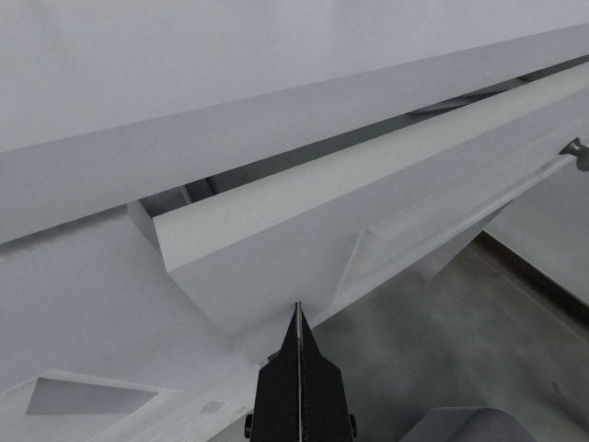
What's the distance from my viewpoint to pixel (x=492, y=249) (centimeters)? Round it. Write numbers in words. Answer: Eighty-five centimetres.
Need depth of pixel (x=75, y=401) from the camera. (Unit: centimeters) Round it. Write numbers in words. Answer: Ten centimetres.
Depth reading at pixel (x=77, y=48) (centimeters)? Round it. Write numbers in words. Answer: Six centimetres.
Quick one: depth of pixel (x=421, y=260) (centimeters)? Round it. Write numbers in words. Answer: Seventy-eight centimetres.
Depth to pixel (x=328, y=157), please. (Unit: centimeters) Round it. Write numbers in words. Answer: Seven centimetres.
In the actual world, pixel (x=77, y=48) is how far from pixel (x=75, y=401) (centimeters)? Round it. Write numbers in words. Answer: Fourteen centimetres.
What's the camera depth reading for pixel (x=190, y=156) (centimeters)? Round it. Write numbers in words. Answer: Five centimetres.
